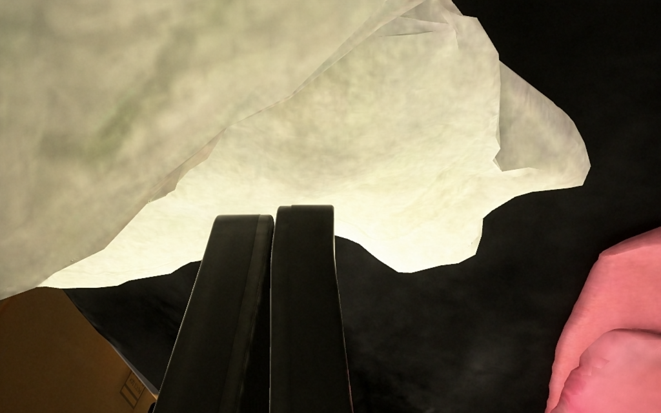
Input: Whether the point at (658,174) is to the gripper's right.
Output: Yes.
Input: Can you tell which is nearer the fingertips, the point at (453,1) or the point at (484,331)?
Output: The point at (453,1).
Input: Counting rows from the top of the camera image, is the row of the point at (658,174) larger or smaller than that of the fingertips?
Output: Smaller.
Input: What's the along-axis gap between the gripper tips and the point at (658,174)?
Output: 47 millimetres.
